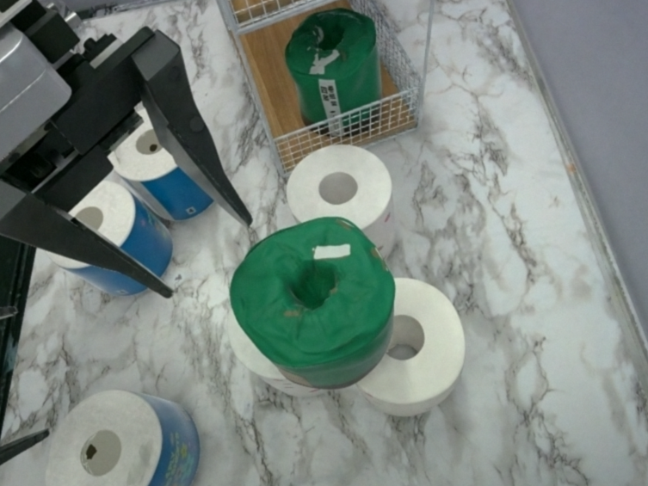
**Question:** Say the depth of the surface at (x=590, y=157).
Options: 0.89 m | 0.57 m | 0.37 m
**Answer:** 0.57 m

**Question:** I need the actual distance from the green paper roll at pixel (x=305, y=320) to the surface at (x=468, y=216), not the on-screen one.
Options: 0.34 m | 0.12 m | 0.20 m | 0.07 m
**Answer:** 0.34 m

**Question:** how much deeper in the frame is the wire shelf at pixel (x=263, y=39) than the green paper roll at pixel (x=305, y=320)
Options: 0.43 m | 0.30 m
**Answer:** 0.43 m

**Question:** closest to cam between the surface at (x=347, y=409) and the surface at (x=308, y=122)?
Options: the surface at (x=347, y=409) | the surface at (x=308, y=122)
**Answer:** the surface at (x=347, y=409)

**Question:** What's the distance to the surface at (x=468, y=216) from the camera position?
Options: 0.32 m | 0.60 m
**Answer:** 0.60 m

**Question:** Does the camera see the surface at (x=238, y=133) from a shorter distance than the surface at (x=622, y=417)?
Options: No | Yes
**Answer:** No

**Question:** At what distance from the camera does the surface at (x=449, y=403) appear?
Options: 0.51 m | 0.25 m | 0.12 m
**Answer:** 0.51 m

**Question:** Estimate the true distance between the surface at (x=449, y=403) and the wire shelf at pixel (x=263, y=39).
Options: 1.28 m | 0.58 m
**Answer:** 0.58 m

